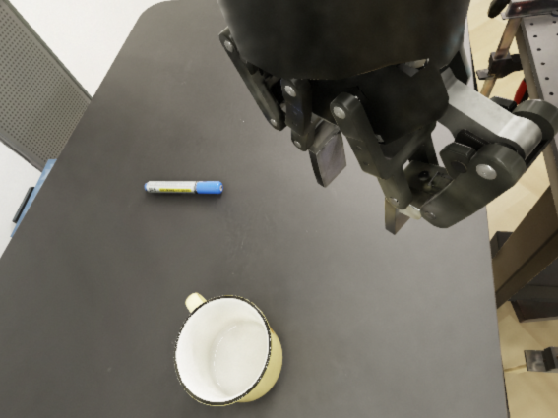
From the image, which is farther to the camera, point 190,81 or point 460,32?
point 190,81

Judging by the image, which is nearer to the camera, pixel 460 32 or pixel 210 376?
pixel 460 32

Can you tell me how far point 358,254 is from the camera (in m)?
0.446

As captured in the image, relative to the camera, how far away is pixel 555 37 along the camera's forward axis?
0.540m

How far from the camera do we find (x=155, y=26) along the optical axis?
80.8 centimetres

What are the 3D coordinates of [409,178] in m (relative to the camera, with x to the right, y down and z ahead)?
(0.058, -0.014, 0.162)

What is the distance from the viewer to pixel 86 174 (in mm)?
618

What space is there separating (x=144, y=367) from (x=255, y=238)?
205 millimetres

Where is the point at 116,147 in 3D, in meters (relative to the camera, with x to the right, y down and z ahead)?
(-0.288, -0.110, 0.636)

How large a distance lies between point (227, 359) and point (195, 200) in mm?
236

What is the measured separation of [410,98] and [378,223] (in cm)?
36.4

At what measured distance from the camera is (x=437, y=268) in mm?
418

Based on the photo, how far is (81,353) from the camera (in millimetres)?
458

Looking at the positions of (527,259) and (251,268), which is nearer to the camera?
(251,268)

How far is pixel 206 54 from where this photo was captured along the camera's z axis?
2.345 ft

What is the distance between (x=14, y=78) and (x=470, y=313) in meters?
1.176

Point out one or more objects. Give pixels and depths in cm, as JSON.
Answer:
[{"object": "yellow cup", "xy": [218, 372], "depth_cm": 40.3}]

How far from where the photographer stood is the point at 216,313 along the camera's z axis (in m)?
0.381
